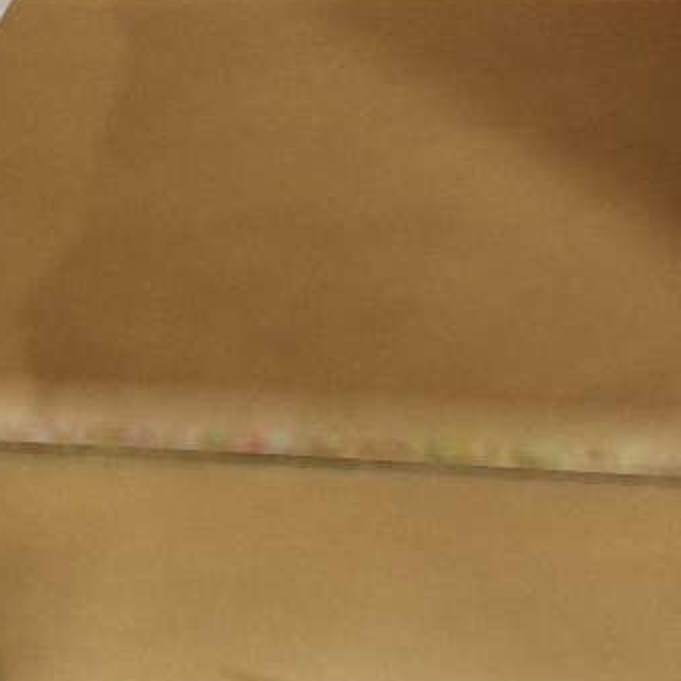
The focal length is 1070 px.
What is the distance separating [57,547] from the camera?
0.071 metres

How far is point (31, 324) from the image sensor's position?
6.7 centimetres

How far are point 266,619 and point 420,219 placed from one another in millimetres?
30

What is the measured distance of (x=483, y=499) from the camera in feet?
0.208

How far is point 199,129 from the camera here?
0.079 metres

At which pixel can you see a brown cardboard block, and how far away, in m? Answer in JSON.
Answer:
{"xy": [394, 452], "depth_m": 0.062}

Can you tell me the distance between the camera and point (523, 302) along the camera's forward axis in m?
0.068

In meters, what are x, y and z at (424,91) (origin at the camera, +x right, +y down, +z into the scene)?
(0.007, -0.019, 0.081)

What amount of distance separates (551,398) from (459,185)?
0.73 inches

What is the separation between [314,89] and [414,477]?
34 millimetres

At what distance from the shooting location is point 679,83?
0.079 meters

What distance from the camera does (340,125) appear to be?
0.258 ft

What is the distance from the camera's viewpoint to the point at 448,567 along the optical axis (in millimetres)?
70

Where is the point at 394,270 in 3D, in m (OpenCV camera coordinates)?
(0.004, -0.005, 0.070)

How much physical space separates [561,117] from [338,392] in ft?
0.096
